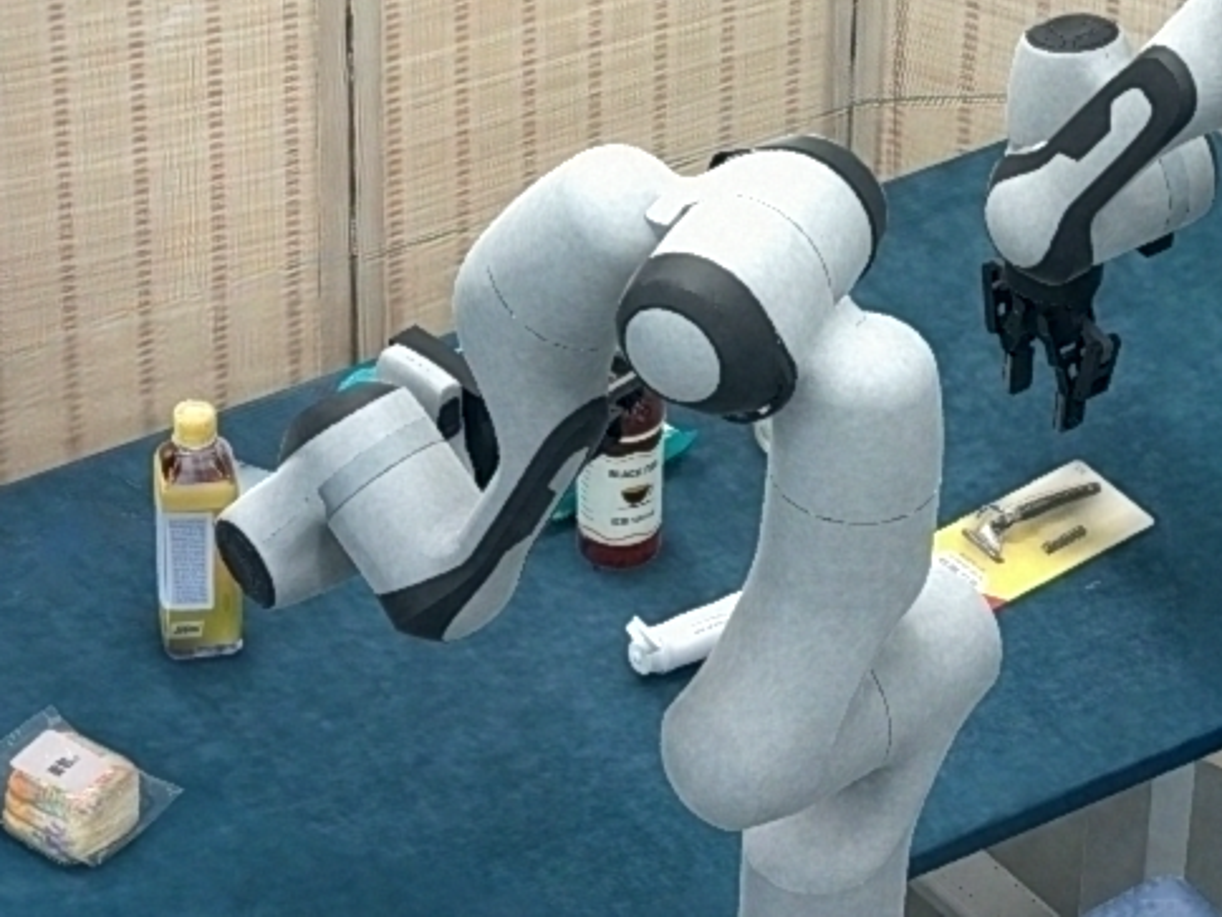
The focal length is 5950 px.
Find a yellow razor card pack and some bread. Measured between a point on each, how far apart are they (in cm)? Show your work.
Yellow razor card pack: at (983, 549), depth ≈ 455.4 cm
Bread: at (59, 774), depth ≈ 421.6 cm
Offset across the image ≈ 67.0 cm
Depth offset = 455.4 - 421.6 = 33.8 cm
Straight-line distance = √(offset across the image² + depth offset²) = √(67.0² + 33.8²) = 75.0 cm
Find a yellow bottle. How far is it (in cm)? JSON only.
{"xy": [190, 546], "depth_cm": 434.8}
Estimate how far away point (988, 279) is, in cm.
450.3
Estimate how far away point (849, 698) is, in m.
3.788
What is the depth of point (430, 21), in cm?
494.4
